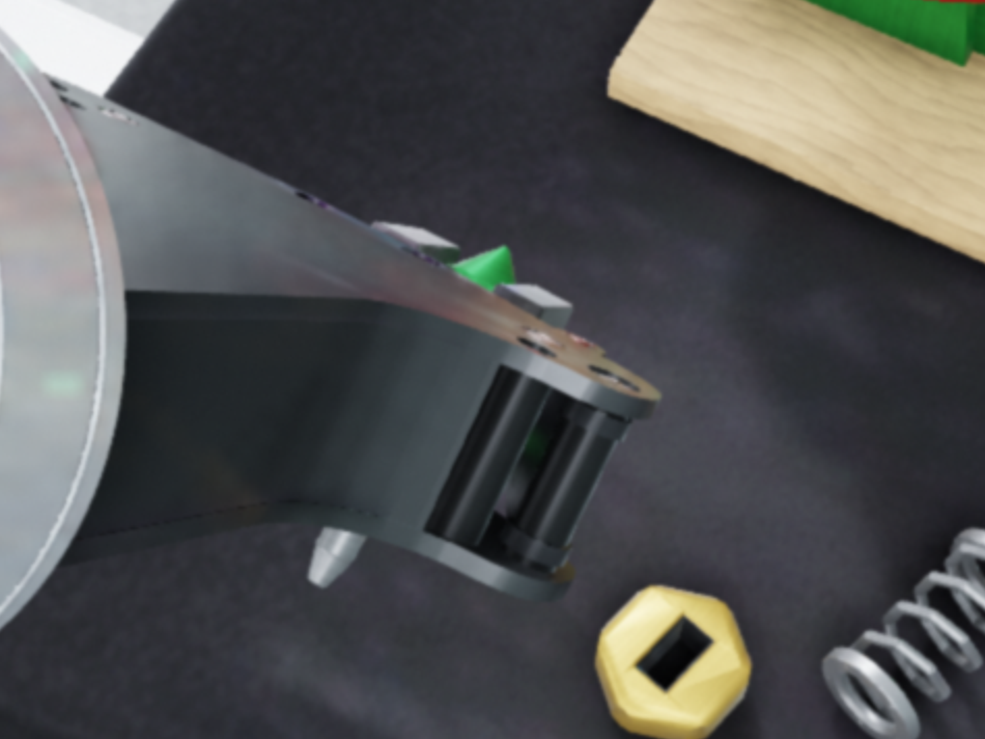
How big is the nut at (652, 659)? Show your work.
Actual span ≈ 2.8 cm
Edges: (597, 647), (748, 682)
Span in pixels = √((748 − 597)² + (682 − 647)²) = 155 px
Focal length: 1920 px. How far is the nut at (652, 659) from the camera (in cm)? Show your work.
Distance = focal length × actual span ÷ span in pixels = 1920 × 2.8 ÷ 155 = 34.7 cm
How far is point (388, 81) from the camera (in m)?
0.42
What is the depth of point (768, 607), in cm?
36.1
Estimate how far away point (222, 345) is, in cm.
16.4
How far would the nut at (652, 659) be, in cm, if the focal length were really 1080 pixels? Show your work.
Distance = focal length × actual span ÷ span in pixels = 1080 × 2.8 ÷ 155 = 19.5 cm
